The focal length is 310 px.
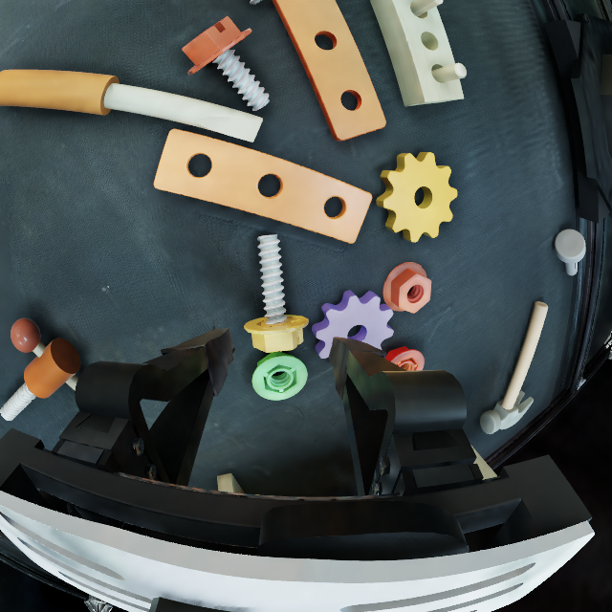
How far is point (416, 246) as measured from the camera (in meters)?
0.19

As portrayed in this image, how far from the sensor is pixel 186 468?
96mm

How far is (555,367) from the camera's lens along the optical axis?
0.33m

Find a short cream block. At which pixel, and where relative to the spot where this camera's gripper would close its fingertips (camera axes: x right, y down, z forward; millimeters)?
(426, 76), offset (74, -135, -29)

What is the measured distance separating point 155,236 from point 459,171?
18.6 cm

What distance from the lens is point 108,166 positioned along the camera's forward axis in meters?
0.12

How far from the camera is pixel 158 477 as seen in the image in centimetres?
7.9

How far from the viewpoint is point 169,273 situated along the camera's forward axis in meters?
0.15

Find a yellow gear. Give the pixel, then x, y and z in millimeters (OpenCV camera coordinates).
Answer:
(437, 206), at (78, -60, 167)

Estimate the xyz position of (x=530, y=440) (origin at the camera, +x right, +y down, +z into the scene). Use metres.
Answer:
(0.364, 0.218, 0.377)

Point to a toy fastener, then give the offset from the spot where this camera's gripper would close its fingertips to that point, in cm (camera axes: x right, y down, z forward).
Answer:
(566, 244), offset (25.1, -7.3, 6.0)

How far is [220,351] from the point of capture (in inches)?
5.11

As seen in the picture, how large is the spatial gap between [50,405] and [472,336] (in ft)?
1.11

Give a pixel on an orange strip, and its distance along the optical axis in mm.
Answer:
[333,72], 124 mm

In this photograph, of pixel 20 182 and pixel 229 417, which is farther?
pixel 229 417

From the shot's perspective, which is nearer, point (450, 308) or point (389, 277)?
point (389, 277)

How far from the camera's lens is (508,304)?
23.7 cm

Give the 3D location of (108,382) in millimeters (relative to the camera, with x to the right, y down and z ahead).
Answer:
(-52, 20, 69)

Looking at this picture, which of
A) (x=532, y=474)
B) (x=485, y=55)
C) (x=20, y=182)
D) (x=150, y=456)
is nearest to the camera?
(x=532, y=474)

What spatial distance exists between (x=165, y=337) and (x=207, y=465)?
12.4 centimetres

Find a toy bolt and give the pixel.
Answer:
(289, 329)

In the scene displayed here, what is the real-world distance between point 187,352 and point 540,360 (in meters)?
0.39
